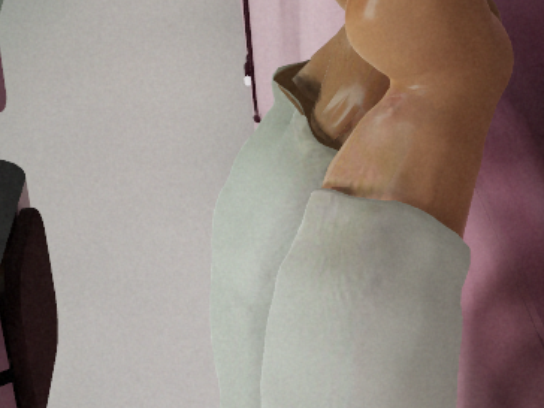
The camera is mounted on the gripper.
- Which object lies further away from the lens, the baby doll at (357, 166) or the dark red cord at (248, 69)?
A: the baby doll
B: the dark red cord
- B
- Which object lies further away from the lens, pixel (153, 366) or pixel (163, 123)?
A: pixel (163, 123)
B: pixel (153, 366)
- A
- Which object lies further away from the lens, pixel (148, 109) or pixel (138, 308)?
A: pixel (148, 109)
B: pixel (138, 308)
- A
- Which object lies further away from the lens, pixel (42, 150) or pixel (461, 0)?
A: pixel (42, 150)
B: pixel (461, 0)
- A
- More than 0.7 m between the camera and pixel (345, 135)?
A: Yes
B: No
- B
- Between the baby doll at (357, 166) and the dark red cord at (248, 69), what's the distance?
A: 0.9 m
B: 2.9 m
C: 1.6 m
D: 0.5 m
- C
- Between pixel (138, 308) and pixel (163, 123), how far is it?
A: 0.5 m
B: 0.9 m
- A
